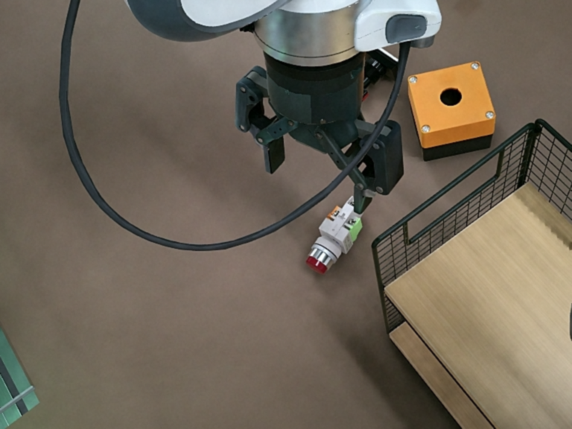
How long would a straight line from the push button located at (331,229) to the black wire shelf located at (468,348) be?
Roughly 23.3cm.
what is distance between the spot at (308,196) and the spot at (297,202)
My estimate is 1.4cm.
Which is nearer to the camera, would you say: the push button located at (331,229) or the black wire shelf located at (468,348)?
That would be the black wire shelf.
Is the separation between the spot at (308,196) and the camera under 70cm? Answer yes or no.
no
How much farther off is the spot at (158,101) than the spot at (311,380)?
Depth difference is 16.7cm.
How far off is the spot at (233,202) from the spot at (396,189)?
approx 17.9cm
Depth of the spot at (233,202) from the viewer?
The camera is 90.1cm from the spot at (233,202).
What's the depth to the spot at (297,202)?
It's roughly 88.8cm from the lens.
